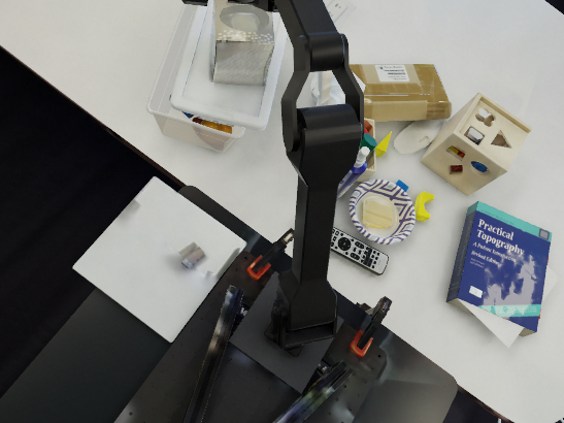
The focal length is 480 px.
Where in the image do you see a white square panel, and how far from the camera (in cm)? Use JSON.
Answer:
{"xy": [181, 245], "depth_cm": 81.6}

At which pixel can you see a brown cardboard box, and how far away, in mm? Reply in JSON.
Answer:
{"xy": [413, 91], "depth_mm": 1174}

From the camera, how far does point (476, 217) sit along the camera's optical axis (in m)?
1.11

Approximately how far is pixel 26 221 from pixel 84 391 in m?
1.13

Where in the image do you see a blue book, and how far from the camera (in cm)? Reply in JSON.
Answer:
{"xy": [480, 277], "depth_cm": 105.9}

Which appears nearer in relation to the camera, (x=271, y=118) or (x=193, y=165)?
(x=193, y=165)

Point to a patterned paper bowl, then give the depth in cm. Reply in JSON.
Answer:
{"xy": [382, 190], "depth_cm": 110.5}

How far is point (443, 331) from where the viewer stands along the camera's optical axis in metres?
1.04

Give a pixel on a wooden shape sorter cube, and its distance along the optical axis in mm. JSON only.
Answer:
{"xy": [494, 142], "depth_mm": 1181}

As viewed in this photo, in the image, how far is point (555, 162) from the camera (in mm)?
1274

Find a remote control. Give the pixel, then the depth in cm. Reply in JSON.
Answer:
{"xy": [350, 250], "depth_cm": 103.3}

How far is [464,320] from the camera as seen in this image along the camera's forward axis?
1.06 m

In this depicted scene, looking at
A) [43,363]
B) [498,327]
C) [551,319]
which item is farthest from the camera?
[551,319]

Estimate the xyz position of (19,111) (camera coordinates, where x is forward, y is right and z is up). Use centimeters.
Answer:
(175.6, -100.4, 38.1)

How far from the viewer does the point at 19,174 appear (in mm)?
1675

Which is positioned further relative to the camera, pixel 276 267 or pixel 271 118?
pixel 271 118

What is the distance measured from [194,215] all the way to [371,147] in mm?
442

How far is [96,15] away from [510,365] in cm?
121.2

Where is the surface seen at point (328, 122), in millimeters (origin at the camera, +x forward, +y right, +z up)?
(515, 48, 94)

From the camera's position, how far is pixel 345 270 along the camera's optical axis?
3.403 feet

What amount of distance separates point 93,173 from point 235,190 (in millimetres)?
932

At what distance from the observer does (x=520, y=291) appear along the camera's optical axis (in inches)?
41.99

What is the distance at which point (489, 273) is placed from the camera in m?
1.07
